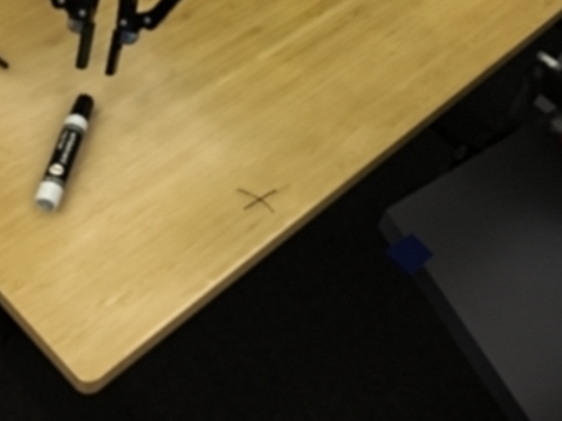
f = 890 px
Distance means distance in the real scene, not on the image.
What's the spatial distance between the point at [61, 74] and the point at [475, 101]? approx. 4.0 feet
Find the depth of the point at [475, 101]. approx. 6.1 feet
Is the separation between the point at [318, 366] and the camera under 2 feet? no
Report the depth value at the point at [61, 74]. approx. 2.6 feet
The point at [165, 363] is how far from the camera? approx. 4.6 feet
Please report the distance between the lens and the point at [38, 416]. approx. 4.3 feet
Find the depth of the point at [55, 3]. approx. 2.3 feet
